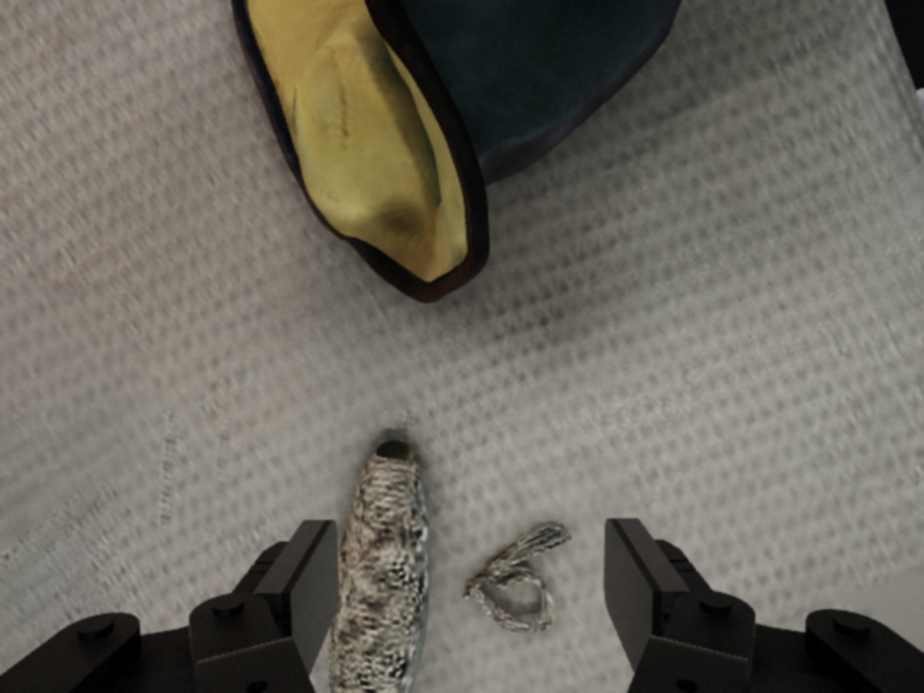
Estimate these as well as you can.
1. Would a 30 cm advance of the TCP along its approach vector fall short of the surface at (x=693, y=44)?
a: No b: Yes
a: No
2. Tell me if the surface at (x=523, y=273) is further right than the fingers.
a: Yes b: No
a: Yes
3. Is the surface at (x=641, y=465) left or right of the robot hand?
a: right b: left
a: right
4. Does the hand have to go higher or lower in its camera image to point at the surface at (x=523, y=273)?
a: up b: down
a: up
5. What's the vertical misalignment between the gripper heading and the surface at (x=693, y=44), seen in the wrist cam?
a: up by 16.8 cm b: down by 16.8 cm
a: up by 16.8 cm
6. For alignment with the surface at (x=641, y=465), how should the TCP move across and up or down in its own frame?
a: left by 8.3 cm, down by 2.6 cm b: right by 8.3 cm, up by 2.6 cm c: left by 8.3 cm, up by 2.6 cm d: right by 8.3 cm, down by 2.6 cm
d: right by 8.3 cm, down by 2.6 cm
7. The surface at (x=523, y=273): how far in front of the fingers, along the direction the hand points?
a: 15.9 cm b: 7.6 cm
a: 15.9 cm
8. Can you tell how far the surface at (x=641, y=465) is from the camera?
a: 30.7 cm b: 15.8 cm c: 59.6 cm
a: 30.7 cm
